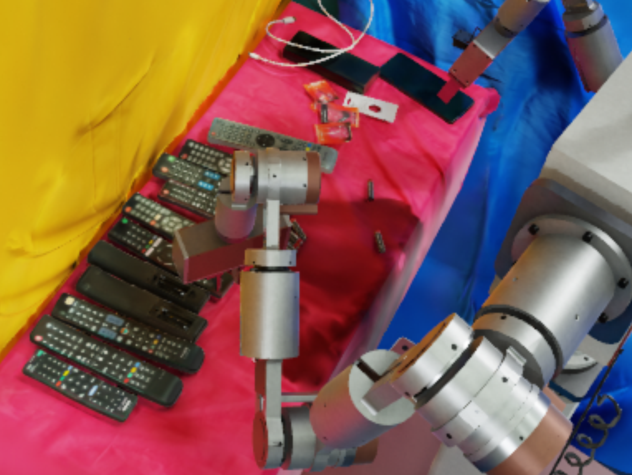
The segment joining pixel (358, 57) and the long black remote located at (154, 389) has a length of 0.78 metres.
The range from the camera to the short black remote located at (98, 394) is 1.66 metres.
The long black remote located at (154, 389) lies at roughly 1.67 metres from the camera.
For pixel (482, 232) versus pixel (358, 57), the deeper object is pixel (482, 232).
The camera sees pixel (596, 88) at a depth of 1.92 metres.
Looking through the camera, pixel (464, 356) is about 1.17 metres away.
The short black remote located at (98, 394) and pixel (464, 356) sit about 0.66 metres from each other.
